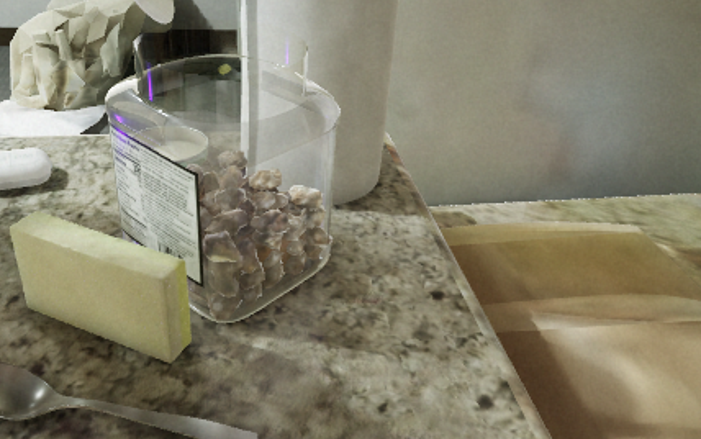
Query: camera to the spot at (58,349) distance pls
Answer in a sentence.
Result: I'd estimate 0.427 m.
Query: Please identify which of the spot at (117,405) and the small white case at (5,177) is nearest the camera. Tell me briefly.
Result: The spot at (117,405).
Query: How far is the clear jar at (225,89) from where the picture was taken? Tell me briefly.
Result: Somewhere near 0.381 m.
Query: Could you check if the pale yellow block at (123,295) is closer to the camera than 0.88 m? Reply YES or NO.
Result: YES.
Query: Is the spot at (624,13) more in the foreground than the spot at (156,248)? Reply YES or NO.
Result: NO.
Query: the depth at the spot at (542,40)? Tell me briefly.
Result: Around 1.993 m.
